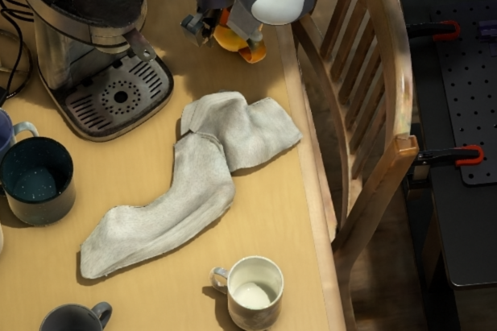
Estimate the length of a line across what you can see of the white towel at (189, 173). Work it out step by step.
Real size ≈ 38.9 cm
Opposite edges: (82, 276), (269, 97)
Apparent size = √((269 - 82)² + (276 - 97)²) = 259 px
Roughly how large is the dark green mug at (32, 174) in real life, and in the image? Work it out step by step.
Real size ≈ 12.8 cm
Opposite edges: (6, 152), (71, 208)
Apparent size = √((71 - 6)² + (208 - 152)²) = 86 px
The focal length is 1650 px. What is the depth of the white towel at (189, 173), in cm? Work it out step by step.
Depth = focal length × real size / apparent size = 1650 × 38.9 / 259 = 247.8 cm
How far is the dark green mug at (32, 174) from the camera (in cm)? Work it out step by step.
Depth = focal length × real size / apparent size = 1650 × 12.8 / 86 = 245.6 cm
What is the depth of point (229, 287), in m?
2.256
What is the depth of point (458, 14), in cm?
253.1
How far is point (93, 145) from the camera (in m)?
2.463
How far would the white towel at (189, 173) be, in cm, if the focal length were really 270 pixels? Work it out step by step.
Depth = focal length × real size / apparent size = 270 × 38.9 / 259 = 40.6 cm
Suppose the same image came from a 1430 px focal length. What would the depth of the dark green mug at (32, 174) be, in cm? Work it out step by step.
Depth = focal length × real size / apparent size = 1430 × 12.8 / 86 = 212.8 cm
